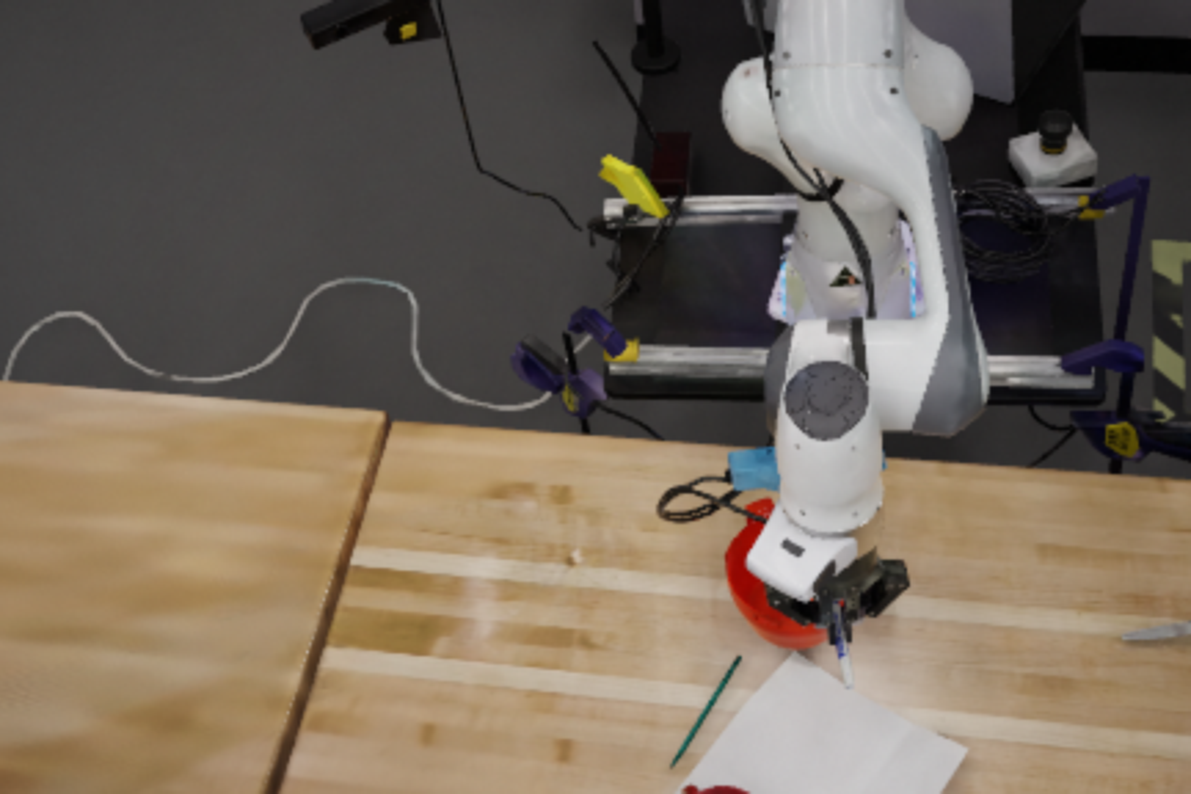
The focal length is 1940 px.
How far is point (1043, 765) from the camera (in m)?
1.855
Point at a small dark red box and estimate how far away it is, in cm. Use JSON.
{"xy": [663, 172], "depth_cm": 244.2}
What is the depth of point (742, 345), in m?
2.304
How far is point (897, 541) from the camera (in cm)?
204.2
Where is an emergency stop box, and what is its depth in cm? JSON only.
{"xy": [1054, 158], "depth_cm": 236.4}
